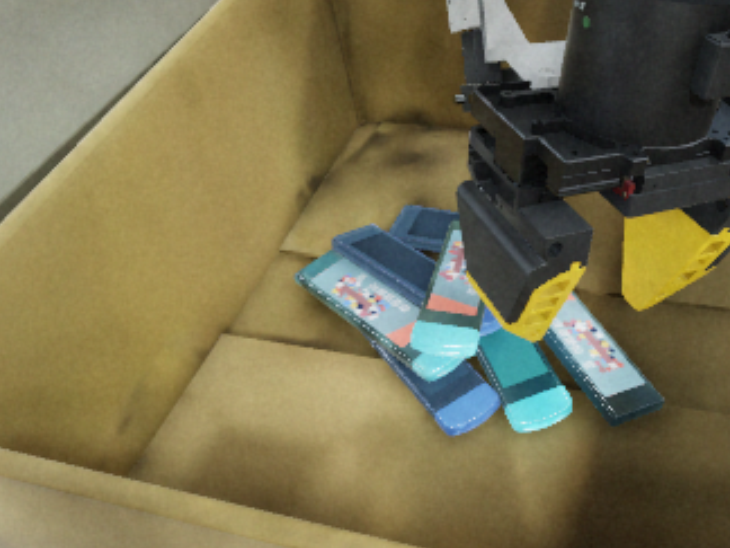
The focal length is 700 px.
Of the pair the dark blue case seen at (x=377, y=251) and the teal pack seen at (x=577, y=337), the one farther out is the dark blue case.
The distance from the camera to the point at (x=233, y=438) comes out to 13.9 inches.
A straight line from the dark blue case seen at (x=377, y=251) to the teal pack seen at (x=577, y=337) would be 4.9 inches long.
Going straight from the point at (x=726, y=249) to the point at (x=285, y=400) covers 8.8 inches.
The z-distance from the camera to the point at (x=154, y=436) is 14.4 inches.
